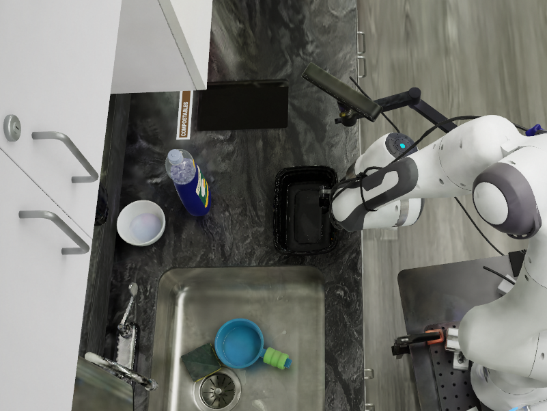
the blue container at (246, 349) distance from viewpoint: 1.94 m
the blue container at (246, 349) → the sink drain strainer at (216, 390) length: 0.12 m
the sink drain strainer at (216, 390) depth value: 1.92 m
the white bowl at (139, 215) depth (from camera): 1.94 m
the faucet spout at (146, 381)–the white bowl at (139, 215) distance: 0.52 m
